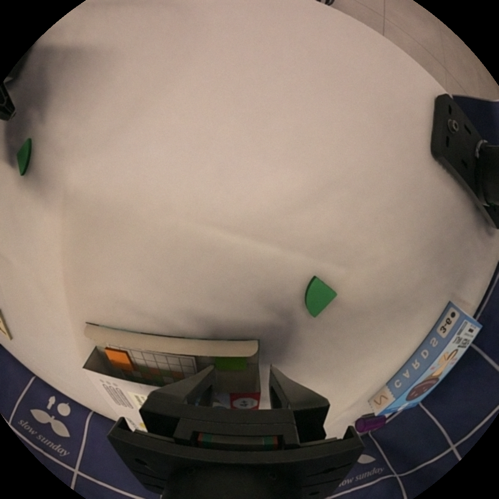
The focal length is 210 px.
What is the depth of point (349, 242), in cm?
13.2
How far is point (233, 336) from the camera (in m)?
0.15
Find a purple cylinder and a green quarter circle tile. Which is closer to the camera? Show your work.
Purple cylinder: pixel (376, 421), depth ≈ 22.1 cm
Green quarter circle tile: pixel (320, 296), depth ≈ 13.9 cm
Comparison: 13.9 < 22.1
Closer to the camera: green quarter circle tile
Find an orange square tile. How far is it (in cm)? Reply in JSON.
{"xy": [122, 362], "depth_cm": 14.8}
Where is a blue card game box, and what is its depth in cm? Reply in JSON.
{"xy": [439, 352], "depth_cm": 15.1}
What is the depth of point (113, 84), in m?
0.09
